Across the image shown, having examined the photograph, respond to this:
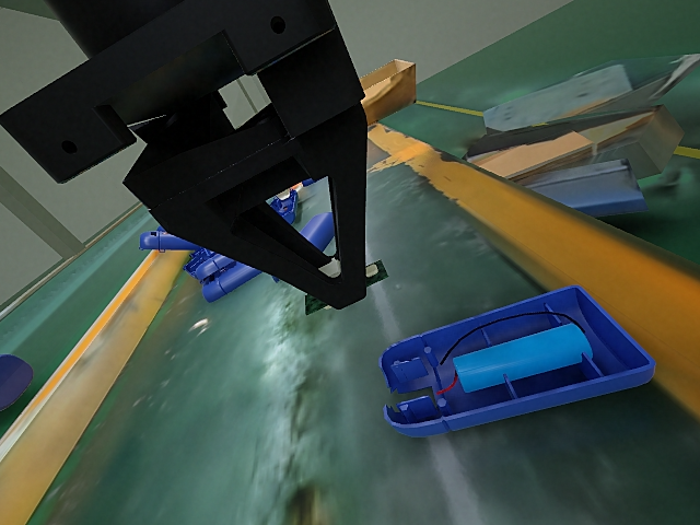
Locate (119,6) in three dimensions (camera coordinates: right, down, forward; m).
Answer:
(-0.049, -0.055, 0.069)

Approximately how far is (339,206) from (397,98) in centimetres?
61.7

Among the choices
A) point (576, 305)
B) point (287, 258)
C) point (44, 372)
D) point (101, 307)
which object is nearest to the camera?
point (287, 258)

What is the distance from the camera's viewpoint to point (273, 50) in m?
0.058

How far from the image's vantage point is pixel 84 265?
61.9 cm

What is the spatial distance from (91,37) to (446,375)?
0.540 ft

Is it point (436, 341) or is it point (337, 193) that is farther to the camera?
point (436, 341)

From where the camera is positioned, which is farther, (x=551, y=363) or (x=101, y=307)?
(x=101, y=307)

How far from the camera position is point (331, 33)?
0.066 metres

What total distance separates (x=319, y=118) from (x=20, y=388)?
1.083 feet

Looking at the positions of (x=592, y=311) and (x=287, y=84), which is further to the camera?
(x=592, y=311)

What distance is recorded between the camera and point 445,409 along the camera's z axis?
123 mm

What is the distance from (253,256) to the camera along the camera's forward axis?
11.0cm

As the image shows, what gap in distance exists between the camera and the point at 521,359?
0.123 metres

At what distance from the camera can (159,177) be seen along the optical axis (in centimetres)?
8.6

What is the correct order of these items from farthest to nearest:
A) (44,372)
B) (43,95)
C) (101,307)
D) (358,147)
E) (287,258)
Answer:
(101,307) → (44,372) → (287,258) → (358,147) → (43,95)

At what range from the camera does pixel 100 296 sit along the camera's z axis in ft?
1.311

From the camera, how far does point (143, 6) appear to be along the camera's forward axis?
6.9 centimetres

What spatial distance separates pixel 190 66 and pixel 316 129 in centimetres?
3.1

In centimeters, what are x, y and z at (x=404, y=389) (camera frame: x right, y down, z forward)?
(2.5, 5.9, 15.0)

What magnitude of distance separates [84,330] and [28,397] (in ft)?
0.256

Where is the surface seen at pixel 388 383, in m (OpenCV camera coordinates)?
(0.018, 0.055, 0.147)

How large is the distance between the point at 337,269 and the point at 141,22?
0.318ft
